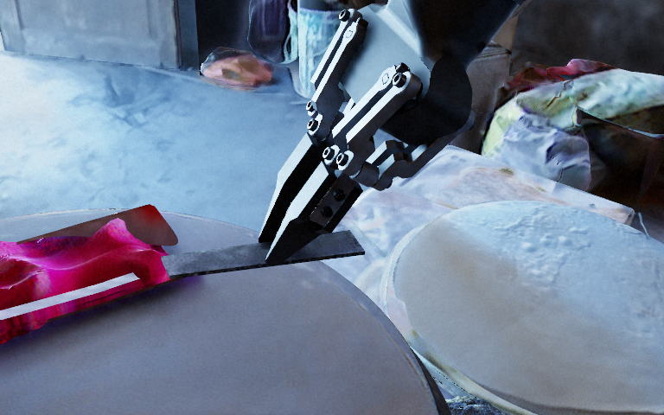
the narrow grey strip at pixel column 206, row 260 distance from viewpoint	364 millimeters
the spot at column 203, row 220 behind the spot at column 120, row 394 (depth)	134 millimeters
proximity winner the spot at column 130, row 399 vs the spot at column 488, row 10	the spot at column 488, row 10
